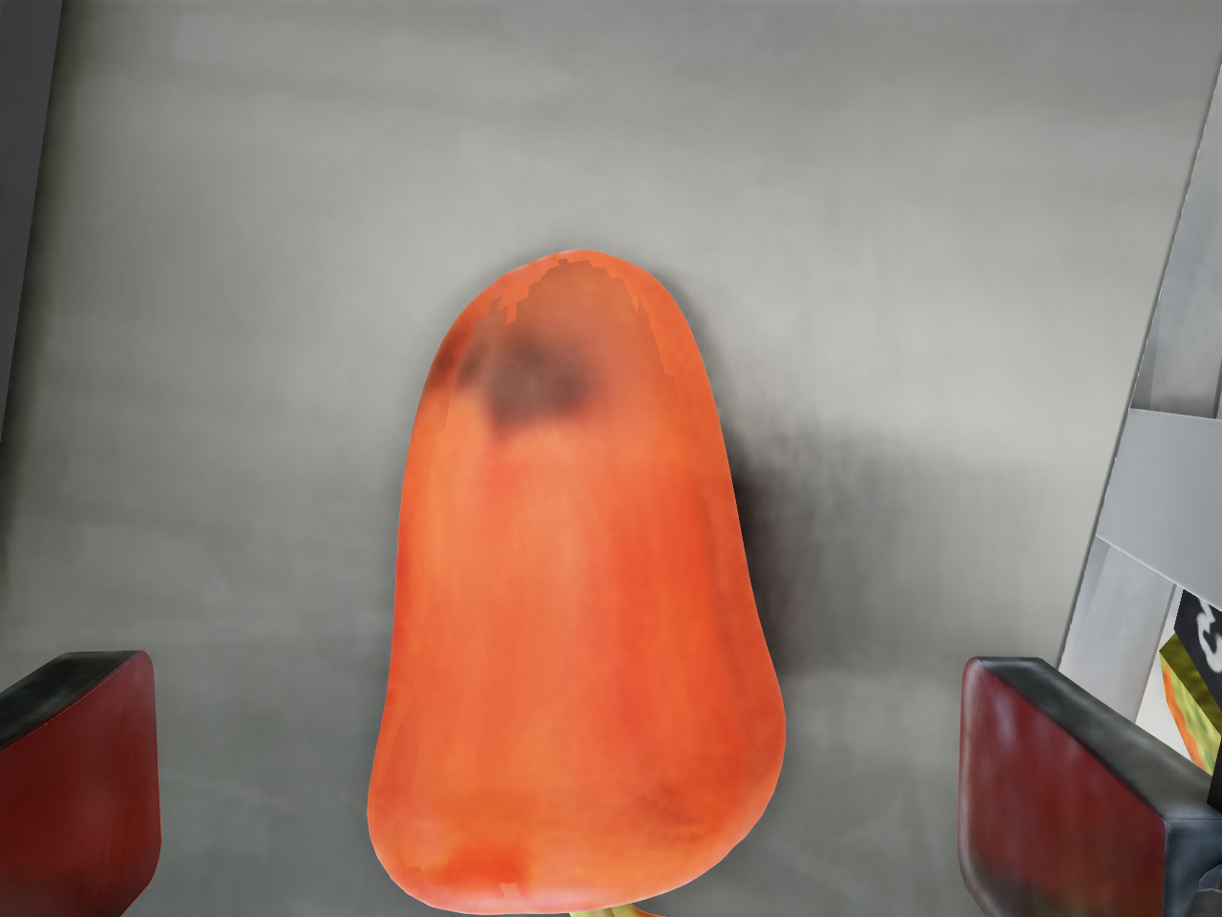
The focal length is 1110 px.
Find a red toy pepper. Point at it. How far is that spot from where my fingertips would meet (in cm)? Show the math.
Where the fingertips would meet: at (560, 707), depth ≈ 11.3 cm
Red toy pepper: at (573, 471), depth ≈ 11.9 cm
Forward = object depth - fingertip depth = 11.9 - 11.3 = 0.6 cm
Right of the fingertips ≈ 0.1 cm
Down from the fingertips ≈ -2.4 cm
Distance = √(forward² + right² + down²) = √(0.6² + 0.1² + (-2.4)²) = 2.5 cm
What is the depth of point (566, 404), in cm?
12.0
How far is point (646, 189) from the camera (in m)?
0.156
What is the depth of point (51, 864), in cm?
8.5
